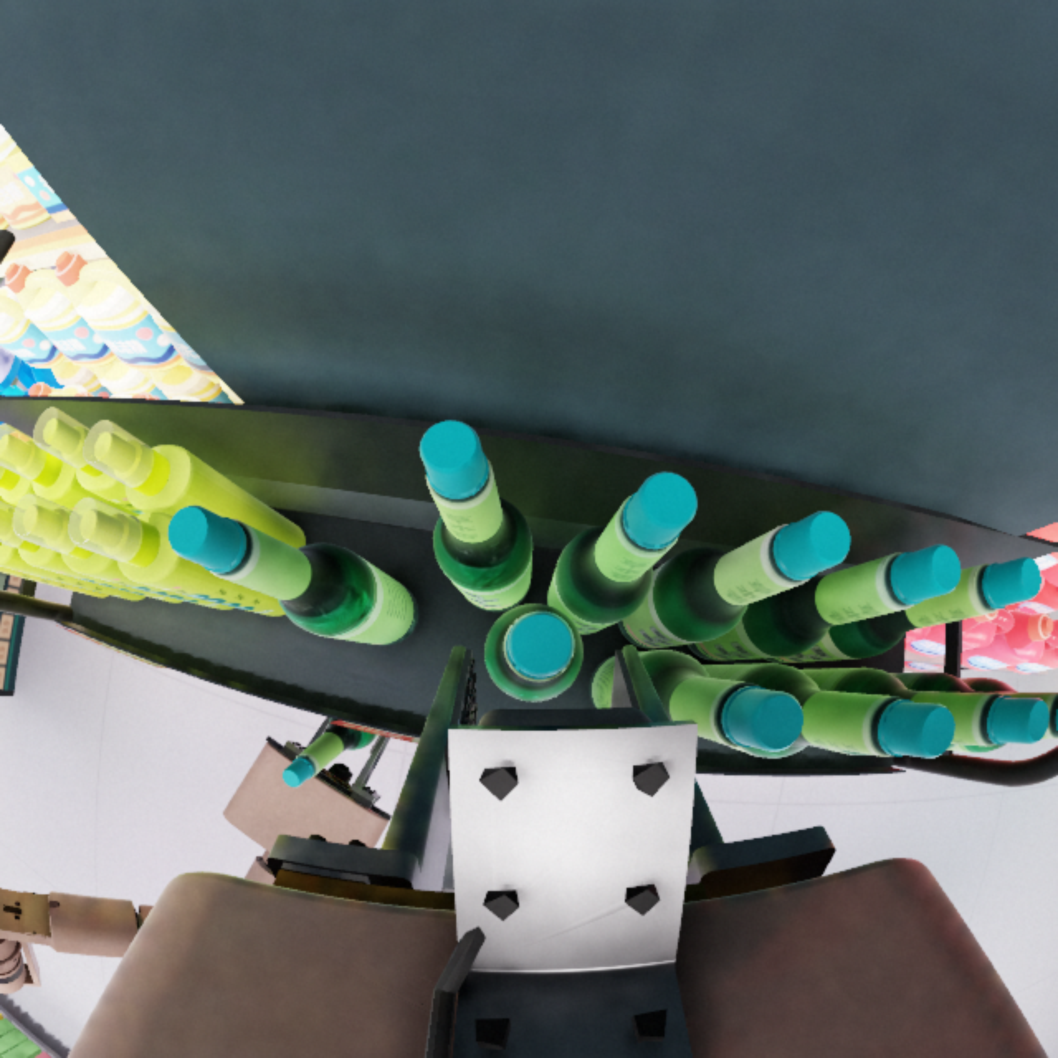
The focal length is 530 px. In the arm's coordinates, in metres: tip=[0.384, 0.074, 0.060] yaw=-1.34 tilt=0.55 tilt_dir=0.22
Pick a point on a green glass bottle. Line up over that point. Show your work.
Green glass bottle: pixel (710, 587)
Going straight down, the gripper lands at: (543, 680)
Gap right in the picture ≈ 0.072 m
Gap up in the picture ≈ 0.035 m
Picture right, in the arm's axes = (cos(yaw), sin(yaw)) = (cos(-1.34), sin(-1.34)) = (0.229, -0.973)
Picture up, in the arm's axes = (-sin(yaw), cos(yaw)) = (0.973, 0.229)
Move = gap right · picture right + gap up · picture up = 0.072 · (0.229, -0.973) + 0.035 · (0.973, 0.229) = (0.051, -0.062) m
New position = tip + move = (0.384, 0.074) + (0.051, -0.062) = (0.435, 0.012) m
Length of the move = √(0.051² + (-0.062)²) = 0.080 m
Lined up before the move (within 0.02 m)? 0.080 ≥ 0.02, so no
